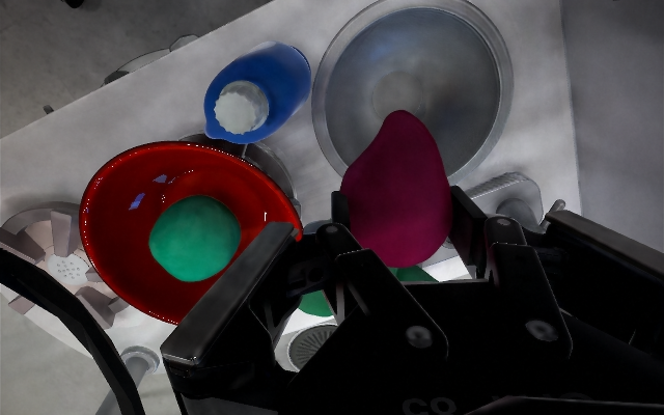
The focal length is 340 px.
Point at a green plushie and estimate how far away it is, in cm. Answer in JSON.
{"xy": [205, 241], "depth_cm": 23.9}
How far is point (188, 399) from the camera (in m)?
0.074
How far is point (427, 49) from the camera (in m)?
0.303
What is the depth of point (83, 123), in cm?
27.9
